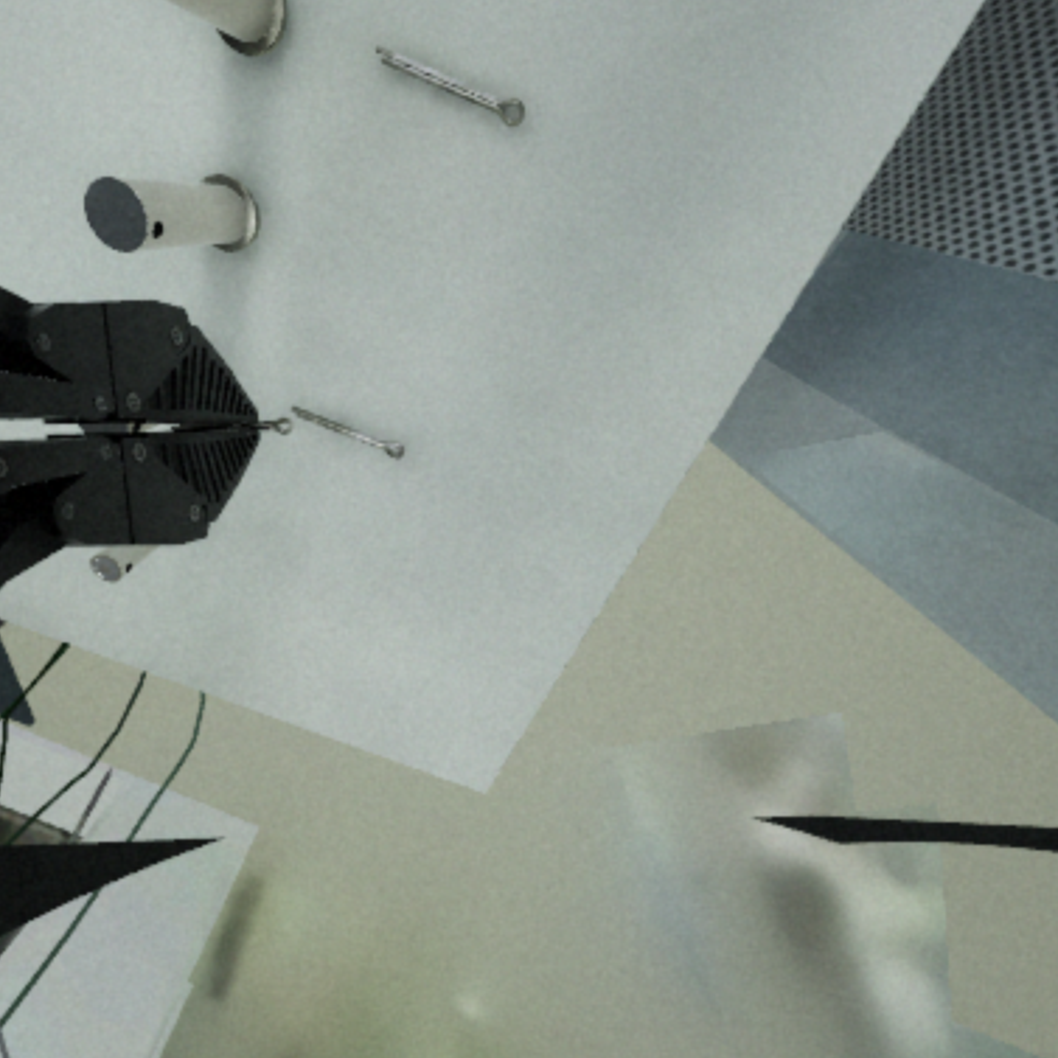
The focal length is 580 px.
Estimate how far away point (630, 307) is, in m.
0.219
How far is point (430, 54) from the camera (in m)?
0.191
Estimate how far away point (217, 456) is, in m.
0.168
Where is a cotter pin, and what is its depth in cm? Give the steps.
Pixel: (461, 91)
Edges: (381, 62), (524, 117)
Size in the image = sqrt((524 - 381)^2 + (117 - 62)^2) = 153 px
True size ≈ 5.1 cm
Distance = focal length * true size / size in the image = 580 * 5.1 / 153 = 19.3 cm
